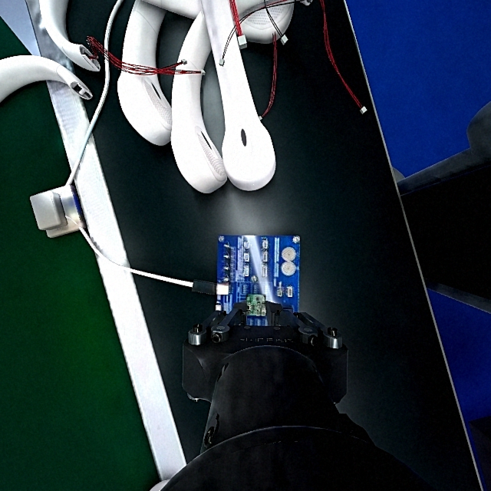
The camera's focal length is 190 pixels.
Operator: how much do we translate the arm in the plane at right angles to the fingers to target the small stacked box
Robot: You'd go 25.2 cm left and 9.8 cm up.
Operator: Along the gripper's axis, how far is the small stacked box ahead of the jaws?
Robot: Around 1.1 cm forward.
